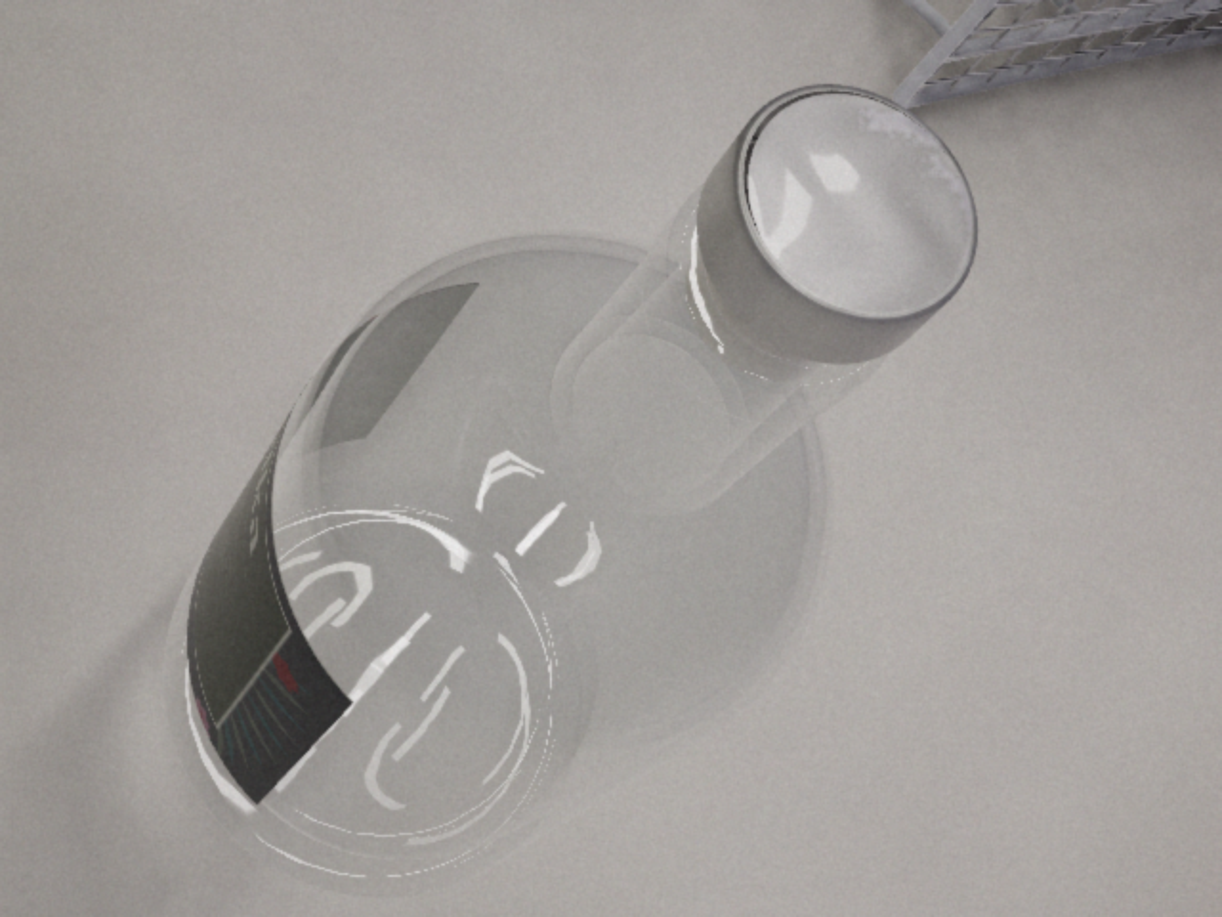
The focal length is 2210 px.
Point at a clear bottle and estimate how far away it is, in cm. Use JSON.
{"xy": [503, 417], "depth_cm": 33.1}
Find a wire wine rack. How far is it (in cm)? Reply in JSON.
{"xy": [961, 33], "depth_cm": 55.2}
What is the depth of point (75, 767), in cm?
45.4
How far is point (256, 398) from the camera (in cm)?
49.5
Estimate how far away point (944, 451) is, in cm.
55.5
